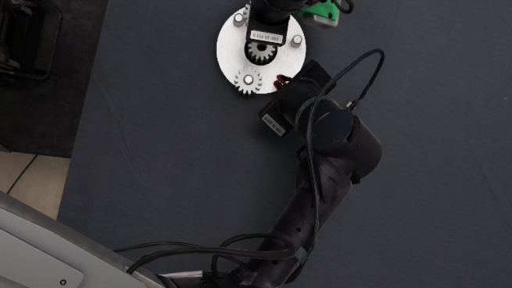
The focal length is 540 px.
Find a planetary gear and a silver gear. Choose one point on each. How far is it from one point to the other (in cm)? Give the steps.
Planetary gear: pixel (267, 51), depth: about 81.4 cm
Silver gear: pixel (255, 83), depth: about 80.8 cm
Gap across the image: about 5.2 cm
Depth gap = 81.4 - 80.8 = 0.6 cm
Total distance = sqrt(gap across the image^2 + depth gap^2) = sqrt(5.2^2 + 0.6^2) = 5.2 cm
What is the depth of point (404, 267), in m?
0.834
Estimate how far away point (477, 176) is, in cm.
82.5
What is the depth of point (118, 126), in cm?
85.5
